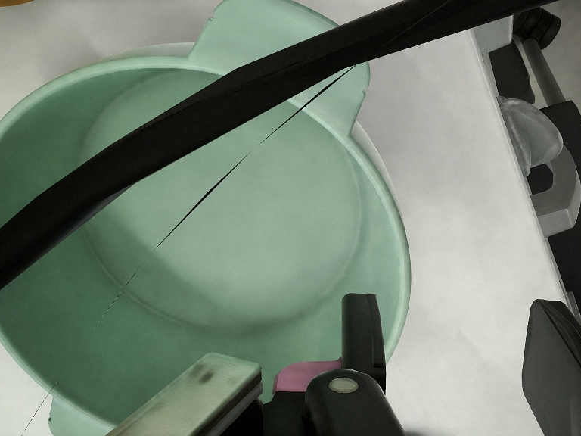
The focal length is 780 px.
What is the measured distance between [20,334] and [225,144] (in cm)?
8.0

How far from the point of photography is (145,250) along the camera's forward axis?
253 mm

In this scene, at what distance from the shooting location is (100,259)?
10.11 inches

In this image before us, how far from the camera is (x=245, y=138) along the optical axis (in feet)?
0.75

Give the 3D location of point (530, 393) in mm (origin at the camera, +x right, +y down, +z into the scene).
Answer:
(50, 37, 162)

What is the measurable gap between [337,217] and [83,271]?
84 millimetres

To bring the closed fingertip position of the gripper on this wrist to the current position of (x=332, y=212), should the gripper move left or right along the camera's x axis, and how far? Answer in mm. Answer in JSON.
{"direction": "left", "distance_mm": 21}

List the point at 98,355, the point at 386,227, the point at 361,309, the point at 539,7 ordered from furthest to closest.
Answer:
the point at 539,7, the point at 98,355, the point at 386,227, the point at 361,309

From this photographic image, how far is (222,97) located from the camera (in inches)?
3.06

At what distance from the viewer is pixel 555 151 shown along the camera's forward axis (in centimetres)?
30.3

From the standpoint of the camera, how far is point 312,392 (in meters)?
0.12

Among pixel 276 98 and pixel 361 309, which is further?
pixel 361 309

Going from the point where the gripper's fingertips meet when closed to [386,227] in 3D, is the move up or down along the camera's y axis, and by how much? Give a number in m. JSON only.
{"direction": "up", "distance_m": 0.022}

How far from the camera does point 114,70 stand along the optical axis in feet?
0.59

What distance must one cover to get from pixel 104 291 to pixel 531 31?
3.054 feet

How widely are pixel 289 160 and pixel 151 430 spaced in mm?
138

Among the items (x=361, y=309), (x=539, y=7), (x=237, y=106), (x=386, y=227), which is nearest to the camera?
(x=237, y=106)

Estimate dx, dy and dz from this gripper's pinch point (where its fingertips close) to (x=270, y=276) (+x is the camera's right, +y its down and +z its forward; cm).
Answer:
(-4.0, -0.6, 8.4)

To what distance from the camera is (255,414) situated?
0.374ft

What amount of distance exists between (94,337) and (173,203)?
50 mm

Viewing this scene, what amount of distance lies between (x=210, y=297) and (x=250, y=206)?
3.7cm

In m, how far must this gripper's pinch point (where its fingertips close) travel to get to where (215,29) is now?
0.08

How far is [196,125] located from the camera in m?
0.08

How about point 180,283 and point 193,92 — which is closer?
point 193,92

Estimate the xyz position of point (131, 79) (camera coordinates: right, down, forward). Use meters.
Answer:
(-0.045, -0.039, 0.224)

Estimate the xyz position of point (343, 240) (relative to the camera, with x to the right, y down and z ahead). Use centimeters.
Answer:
(1.6, 0.7, 24.1)
